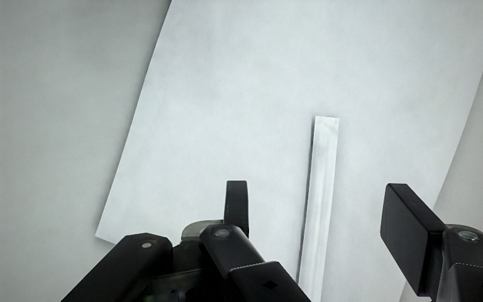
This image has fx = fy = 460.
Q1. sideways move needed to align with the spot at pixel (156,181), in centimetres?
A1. It comes to 7.4 cm to the left.

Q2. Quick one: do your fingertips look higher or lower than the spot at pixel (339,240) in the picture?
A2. The fingertips are higher in the picture.

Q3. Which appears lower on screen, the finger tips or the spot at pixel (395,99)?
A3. The finger tips are lower in the camera image.

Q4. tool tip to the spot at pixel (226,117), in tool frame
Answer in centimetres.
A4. Shift 3.3 cm to the left, 0.5 cm up and 10.8 cm forward.

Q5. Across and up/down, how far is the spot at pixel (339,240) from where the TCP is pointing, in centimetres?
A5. Move 3.3 cm to the right and 6.4 cm down.

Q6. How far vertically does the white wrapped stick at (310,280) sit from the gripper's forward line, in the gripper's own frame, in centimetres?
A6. The white wrapped stick at (310,280) is 8.3 cm down.

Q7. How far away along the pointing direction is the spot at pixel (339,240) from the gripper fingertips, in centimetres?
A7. Around 8.5 cm to go.

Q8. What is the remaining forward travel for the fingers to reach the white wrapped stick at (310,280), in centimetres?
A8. That'd be 7.4 cm.

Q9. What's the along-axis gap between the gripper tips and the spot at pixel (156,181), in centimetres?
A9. Estimated 9.6 cm.

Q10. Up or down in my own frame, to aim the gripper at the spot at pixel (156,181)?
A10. In gripper coordinates, the vertical direction toward the spot at pixel (156,181) is down.

